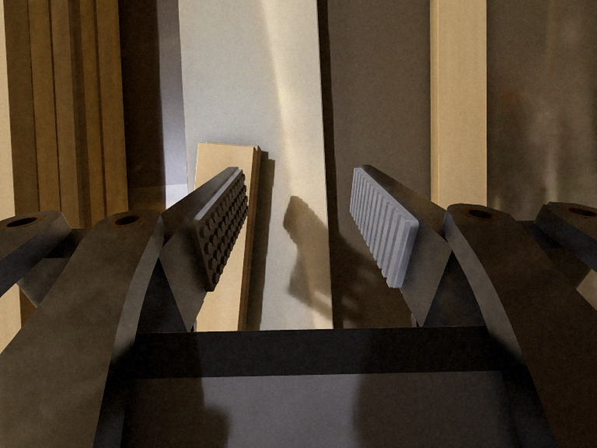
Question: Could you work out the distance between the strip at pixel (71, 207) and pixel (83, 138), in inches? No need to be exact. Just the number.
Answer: 2

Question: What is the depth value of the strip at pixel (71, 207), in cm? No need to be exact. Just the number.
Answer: 13

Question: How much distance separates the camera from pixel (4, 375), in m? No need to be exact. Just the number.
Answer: 0.02

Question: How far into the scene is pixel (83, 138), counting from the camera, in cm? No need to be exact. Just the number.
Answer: 14

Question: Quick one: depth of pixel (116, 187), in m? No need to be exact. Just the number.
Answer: 0.16

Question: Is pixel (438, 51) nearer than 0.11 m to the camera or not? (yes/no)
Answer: no

